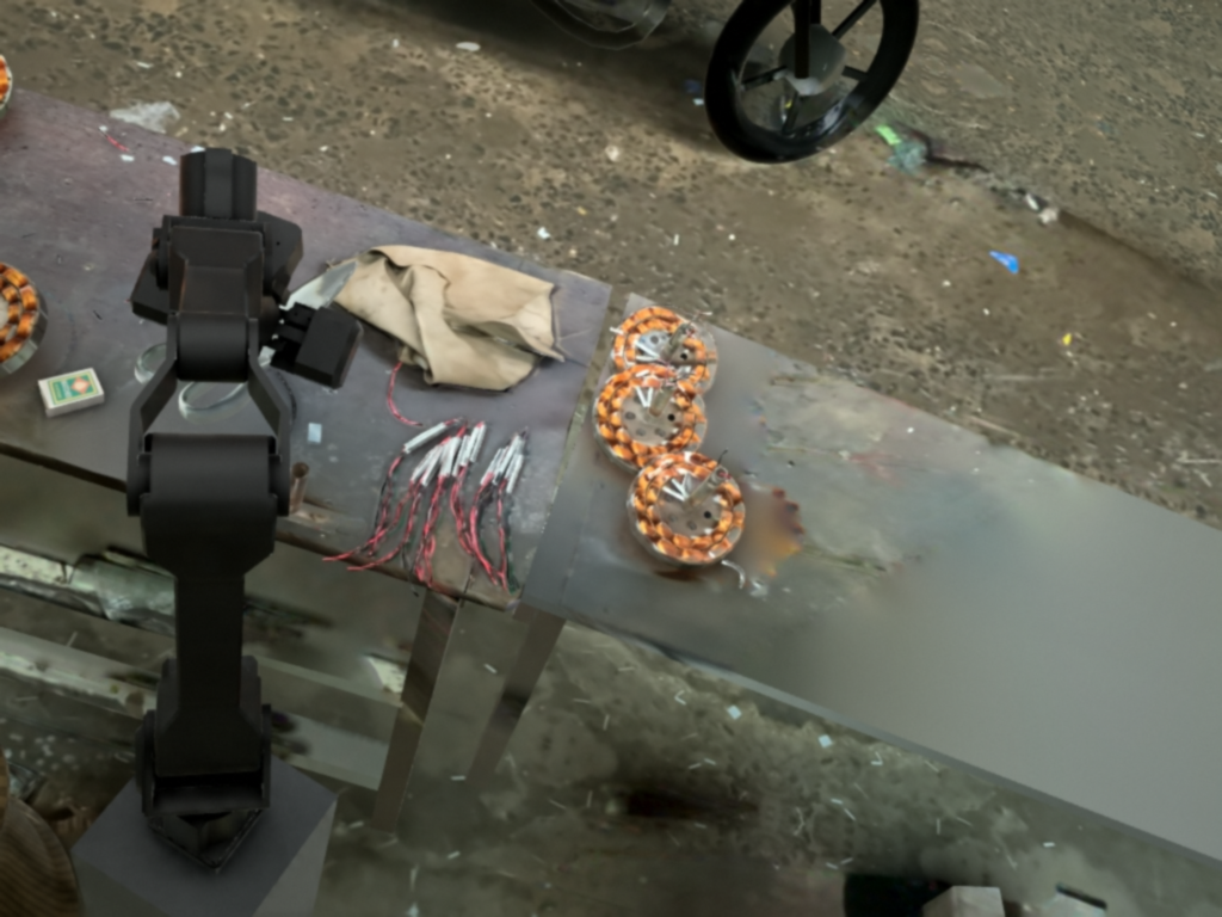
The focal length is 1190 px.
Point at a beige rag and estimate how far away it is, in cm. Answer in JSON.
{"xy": [451, 348], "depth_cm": 121.1}
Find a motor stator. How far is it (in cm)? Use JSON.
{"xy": [690, 512], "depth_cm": 120.2}
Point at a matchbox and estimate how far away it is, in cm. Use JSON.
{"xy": [85, 386], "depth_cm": 110.4}
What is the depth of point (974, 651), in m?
1.25
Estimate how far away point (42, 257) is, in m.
1.19
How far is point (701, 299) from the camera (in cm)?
278.1
